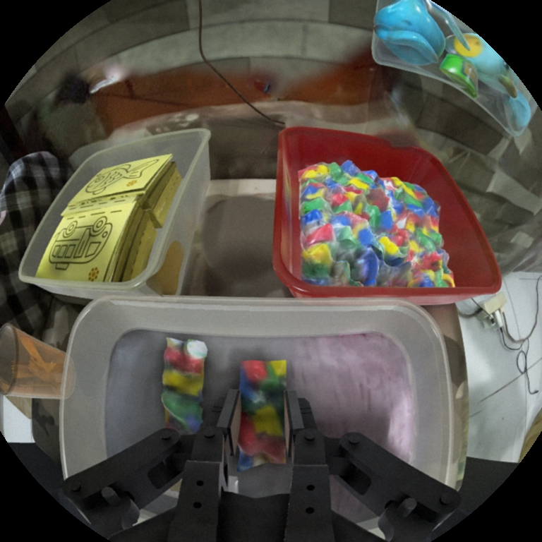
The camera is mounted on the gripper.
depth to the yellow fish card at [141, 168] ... 0.20 meters
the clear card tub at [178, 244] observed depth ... 0.15 meters
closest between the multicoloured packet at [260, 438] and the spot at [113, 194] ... the multicoloured packet at [260, 438]
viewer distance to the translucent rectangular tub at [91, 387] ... 0.11 meters
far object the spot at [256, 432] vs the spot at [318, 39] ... the spot at [318, 39]
